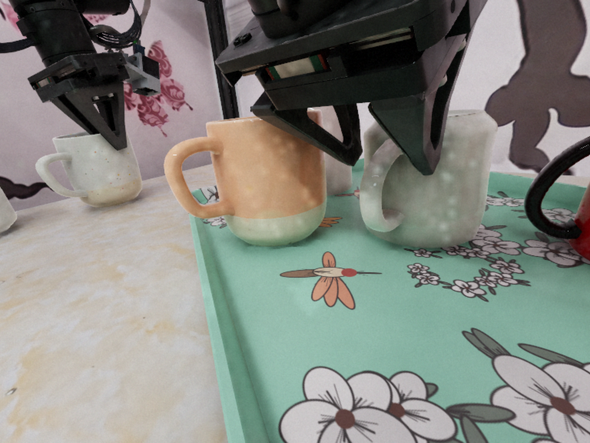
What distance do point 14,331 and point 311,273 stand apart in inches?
7.02

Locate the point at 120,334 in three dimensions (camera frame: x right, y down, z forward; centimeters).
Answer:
(-9.4, 6.1, 14.7)

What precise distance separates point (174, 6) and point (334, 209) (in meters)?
0.61

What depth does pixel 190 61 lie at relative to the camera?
636 mm

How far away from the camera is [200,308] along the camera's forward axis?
0.534 ft

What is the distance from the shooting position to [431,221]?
190 millimetres

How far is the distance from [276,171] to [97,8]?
0.35 meters

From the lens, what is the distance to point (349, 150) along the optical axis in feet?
0.61

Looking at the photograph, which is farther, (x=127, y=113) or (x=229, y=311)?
(x=127, y=113)

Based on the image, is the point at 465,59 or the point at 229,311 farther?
the point at 465,59

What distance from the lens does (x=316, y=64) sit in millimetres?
104

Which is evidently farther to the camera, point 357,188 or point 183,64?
point 183,64

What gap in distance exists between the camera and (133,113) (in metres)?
0.57

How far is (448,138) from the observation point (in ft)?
0.56

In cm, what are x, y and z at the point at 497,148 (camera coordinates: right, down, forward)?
(28.1, -10.2, 40.9)

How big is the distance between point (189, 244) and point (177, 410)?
0.16 meters

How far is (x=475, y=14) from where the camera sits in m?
0.09
